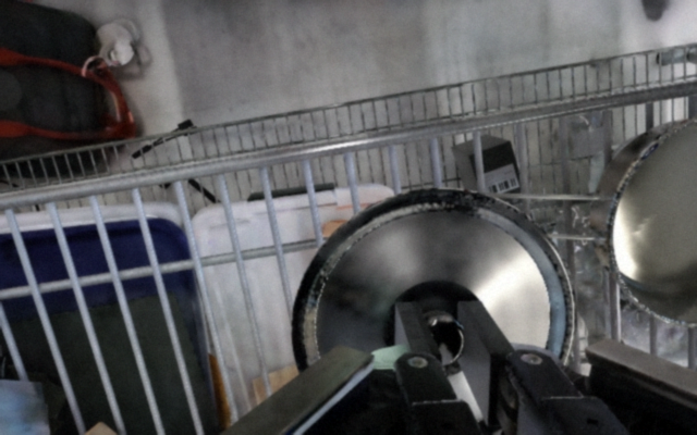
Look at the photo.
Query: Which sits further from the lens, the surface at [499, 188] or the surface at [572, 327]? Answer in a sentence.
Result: As for the surface at [572, 327] and the surface at [499, 188], the farther away is the surface at [499, 188].
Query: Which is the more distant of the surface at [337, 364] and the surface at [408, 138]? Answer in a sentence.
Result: For the surface at [337, 364] versus the surface at [408, 138], the deeper object is the surface at [408, 138].
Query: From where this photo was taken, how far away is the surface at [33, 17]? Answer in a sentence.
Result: The distance from the camera to the surface at [33, 17] comes out to 80.3 centimeters.
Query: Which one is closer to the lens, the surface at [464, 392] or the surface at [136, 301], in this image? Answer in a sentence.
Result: Checking the surface at [464, 392] against the surface at [136, 301], the one with less depth is the surface at [464, 392].
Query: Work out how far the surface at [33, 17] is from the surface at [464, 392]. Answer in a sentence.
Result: The vector from the surface at [33, 17] to the surface at [464, 392] has a length of 91.6 centimeters.
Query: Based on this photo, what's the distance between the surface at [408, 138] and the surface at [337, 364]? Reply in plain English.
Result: Straight-line distance, the surface at [408, 138] to the surface at [337, 364]: 13.4 centimeters.
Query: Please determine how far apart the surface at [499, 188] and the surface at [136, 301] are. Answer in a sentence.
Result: The distance separating the surface at [499, 188] and the surface at [136, 301] is roughly 51.7 centimeters.
